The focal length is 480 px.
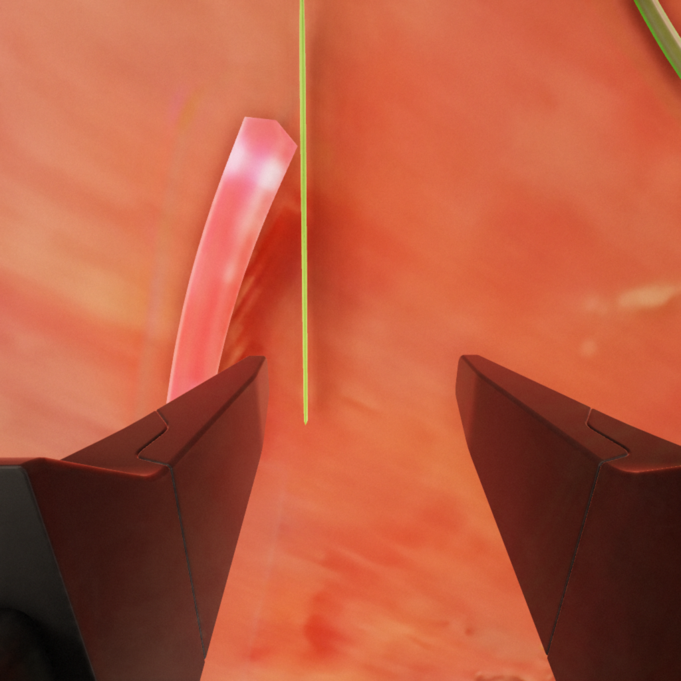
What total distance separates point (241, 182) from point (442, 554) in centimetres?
13.7

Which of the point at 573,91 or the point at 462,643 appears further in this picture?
the point at 462,643

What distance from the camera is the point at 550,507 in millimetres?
71

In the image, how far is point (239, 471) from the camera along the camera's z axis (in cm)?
8.7

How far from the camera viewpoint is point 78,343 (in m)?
0.133

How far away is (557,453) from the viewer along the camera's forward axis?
0.226 ft

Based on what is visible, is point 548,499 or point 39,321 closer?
point 548,499

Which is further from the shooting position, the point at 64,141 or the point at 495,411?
the point at 64,141

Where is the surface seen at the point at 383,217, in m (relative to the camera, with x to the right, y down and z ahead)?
(0.011, -0.031, 0.122)

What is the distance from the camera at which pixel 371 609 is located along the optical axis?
176mm

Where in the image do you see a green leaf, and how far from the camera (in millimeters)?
(303, 211), 114 millimeters

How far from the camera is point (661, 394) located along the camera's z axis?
5.66 inches

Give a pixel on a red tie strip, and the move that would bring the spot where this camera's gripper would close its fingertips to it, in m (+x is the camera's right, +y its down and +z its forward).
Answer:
(240,193), offset (-0.027, -0.041, -0.006)

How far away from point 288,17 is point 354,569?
0.163m

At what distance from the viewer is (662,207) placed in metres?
0.123

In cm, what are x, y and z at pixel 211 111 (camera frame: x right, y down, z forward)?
(-3.0, -5.3, 11.2)

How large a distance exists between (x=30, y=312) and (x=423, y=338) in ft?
0.350

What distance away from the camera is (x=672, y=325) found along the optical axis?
5.32 inches
